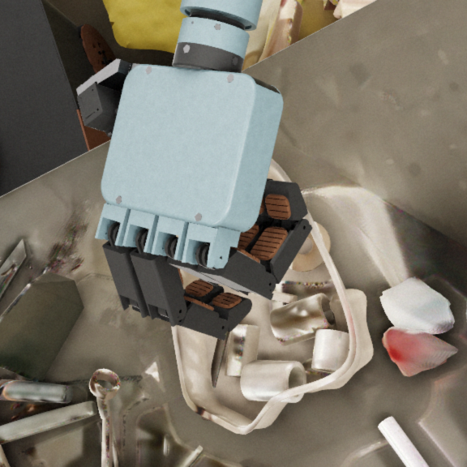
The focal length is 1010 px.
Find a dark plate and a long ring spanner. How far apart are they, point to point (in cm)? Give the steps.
Dark plate: at (36, 310), depth ≈ 74.4 cm
Long ring spanner: at (107, 442), depth ≈ 75.3 cm
Offset in the image plane ≈ 11.1 cm
Depth offset = 75.3 − 74.4 = 0.9 cm
Distance = √(offset in the image plane² + depth offset²) = √(11.1² + 0.9²) = 11.1 cm
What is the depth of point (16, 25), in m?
1.557
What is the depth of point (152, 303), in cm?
63.9
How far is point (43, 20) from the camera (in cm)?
154.1
